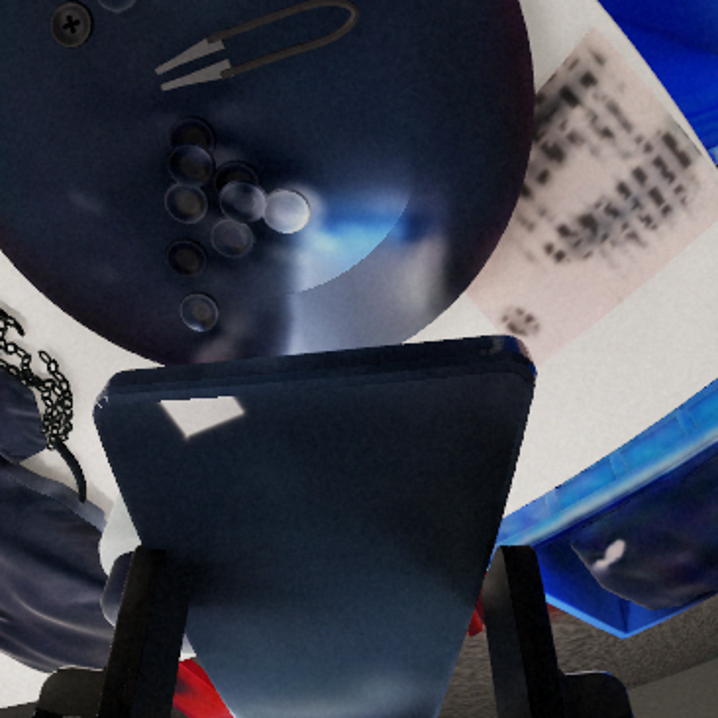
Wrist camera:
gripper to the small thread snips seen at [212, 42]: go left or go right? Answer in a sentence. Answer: Measured against the claw, the small thread snips seen at [212, 42] lie left.
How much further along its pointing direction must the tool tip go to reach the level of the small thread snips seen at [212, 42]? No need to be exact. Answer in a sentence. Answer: In the gripper's forward direction, the gap from the tips to the small thread snips seen at [212, 42] measures 14 centimetres.
